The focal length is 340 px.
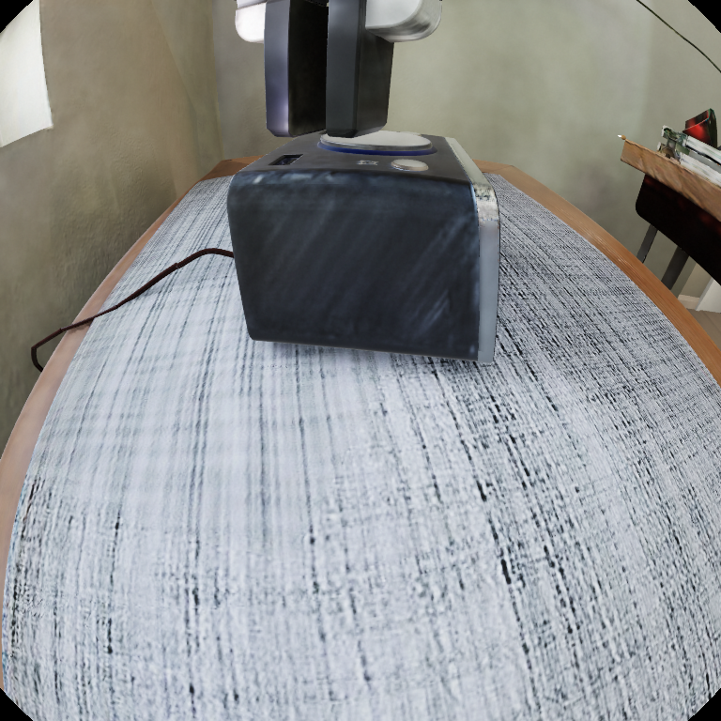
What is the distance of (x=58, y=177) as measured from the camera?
0.17m

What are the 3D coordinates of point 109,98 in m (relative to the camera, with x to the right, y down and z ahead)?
(-0.254, -0.265, 0.195)

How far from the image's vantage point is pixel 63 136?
0.509ft

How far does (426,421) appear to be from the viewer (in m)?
0.10

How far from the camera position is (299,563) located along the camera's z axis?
0.239 feet

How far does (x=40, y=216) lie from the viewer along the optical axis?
15.7cm

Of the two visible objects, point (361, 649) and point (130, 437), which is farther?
point (130, 437)

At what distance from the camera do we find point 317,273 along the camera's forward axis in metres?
0.09

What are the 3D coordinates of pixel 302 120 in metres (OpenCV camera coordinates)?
(-0.014, -0.060, 0.068)

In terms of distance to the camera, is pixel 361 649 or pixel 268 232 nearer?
pixel 361 649

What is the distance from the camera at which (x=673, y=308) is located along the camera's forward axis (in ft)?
0.54

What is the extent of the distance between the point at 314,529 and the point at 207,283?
0.417 feet

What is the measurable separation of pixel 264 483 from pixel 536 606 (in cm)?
8.3

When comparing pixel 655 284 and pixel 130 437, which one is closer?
pixel 130 437

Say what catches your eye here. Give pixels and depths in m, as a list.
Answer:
- small black box (340, 251): 0.085 m
- power cord (39, 369): 0.160 m

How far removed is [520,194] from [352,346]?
28.4 centimetres

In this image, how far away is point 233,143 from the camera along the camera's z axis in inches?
21.74

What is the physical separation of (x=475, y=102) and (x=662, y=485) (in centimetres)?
72.7
